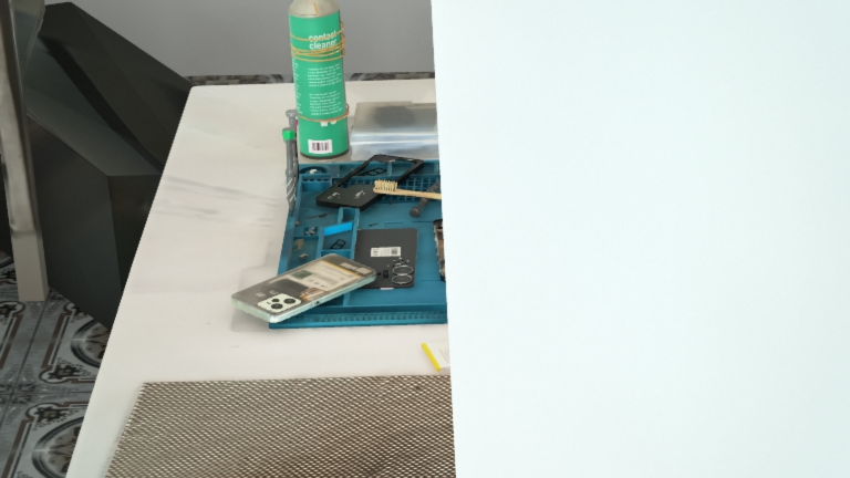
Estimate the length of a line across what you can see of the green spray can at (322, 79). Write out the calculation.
True size ≈ 6.3 cm
Opposite edges: (294, 82), (345, 78)
Apparent size = √((345 - 294)² + (82 - 78)²) = 51 px
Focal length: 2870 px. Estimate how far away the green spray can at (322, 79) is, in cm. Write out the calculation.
Distance = focal length · true size / apparent size = 2870 · 6.3 / 51 = 354.5 cm
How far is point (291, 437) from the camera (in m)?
2.936
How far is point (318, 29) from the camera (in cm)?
354.1
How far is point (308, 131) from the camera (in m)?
3.602
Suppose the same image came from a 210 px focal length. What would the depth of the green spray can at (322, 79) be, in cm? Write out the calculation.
Distance = focal length · true size / apparent size = 210 · 6.3 / 51 = 25.9 cm
